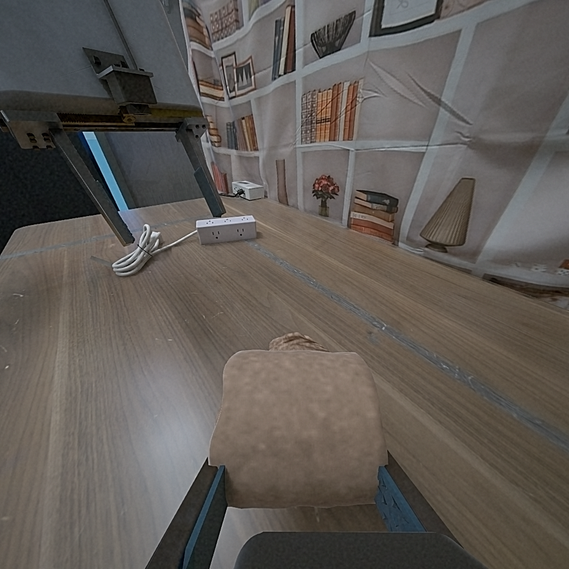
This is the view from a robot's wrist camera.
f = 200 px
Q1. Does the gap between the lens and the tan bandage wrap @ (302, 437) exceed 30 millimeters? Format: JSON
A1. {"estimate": true}

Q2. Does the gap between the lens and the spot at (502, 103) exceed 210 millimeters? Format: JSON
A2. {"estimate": true}

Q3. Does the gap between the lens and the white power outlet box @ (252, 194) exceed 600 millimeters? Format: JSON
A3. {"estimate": true}

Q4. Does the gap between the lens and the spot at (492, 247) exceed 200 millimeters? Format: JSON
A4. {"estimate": true}

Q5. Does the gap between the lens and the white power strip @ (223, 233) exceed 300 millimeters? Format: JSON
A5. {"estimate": true}

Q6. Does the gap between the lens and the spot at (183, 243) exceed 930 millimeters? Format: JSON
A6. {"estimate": false}

